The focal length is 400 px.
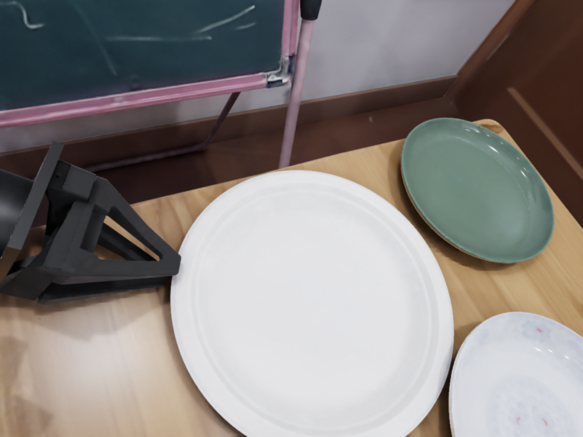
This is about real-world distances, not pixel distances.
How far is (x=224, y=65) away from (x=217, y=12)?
71 mm

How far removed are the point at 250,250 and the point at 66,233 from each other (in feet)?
0.49

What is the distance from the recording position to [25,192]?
224 mm

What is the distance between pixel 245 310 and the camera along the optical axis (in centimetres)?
31.3

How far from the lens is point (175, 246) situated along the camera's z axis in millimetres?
325

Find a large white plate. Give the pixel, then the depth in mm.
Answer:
(281, 330), 313 mm

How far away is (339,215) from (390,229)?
4.9 cm

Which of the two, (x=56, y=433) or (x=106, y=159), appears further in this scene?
(x=106, y=159)

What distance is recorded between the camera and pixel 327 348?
316 millimetres

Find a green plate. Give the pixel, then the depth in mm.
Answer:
(478,172), 451 mm

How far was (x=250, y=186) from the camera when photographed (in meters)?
0.35

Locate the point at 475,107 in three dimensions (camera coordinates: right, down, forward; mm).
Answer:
(725, -436, 1571)

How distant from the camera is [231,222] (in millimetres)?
337

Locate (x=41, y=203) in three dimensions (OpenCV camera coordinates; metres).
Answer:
(-0.633, -0.037, 1.010)

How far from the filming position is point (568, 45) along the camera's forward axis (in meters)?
1.23

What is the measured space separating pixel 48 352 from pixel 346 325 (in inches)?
8.54

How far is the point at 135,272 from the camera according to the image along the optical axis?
256 millimetres

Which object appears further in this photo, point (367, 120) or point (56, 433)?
point (367, 120)

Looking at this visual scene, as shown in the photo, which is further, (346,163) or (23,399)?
(346,163)
